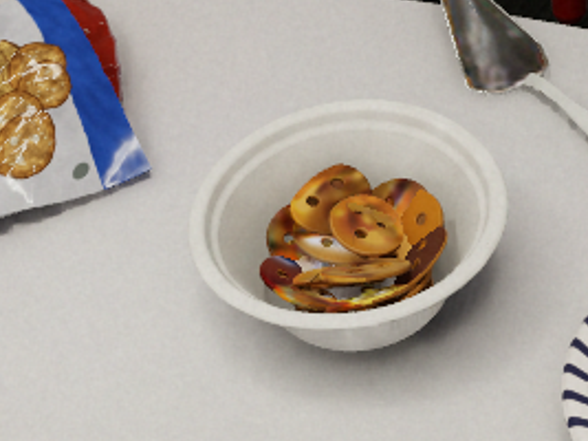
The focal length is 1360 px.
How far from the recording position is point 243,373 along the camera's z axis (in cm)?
64.3

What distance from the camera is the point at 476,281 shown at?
66.1 centimetres

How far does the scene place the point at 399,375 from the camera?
2.058ft

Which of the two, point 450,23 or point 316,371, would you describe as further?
point 450,23

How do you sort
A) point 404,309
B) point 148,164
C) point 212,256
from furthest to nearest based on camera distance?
point 148,164, point 212,256, point 404,309

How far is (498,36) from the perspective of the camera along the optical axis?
77.4cm

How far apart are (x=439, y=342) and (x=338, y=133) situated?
4.57 inches

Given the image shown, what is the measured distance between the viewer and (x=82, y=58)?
2.492ft

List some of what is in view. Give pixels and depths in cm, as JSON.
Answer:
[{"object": "cake server", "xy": [514, 51], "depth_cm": 76.8}]

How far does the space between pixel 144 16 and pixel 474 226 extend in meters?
0.33

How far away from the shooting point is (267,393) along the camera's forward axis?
0.63m

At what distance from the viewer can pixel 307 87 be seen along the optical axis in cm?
78.6

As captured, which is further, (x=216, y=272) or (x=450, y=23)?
(x=450, y=23)

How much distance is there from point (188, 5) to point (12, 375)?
30.0 centimetres

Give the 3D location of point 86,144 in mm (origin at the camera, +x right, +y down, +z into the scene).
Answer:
(-114, -42, 748)

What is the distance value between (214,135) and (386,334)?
0.20 metres

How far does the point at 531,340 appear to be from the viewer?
0.63 m

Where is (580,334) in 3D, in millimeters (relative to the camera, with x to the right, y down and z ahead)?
(121, 48, 585)
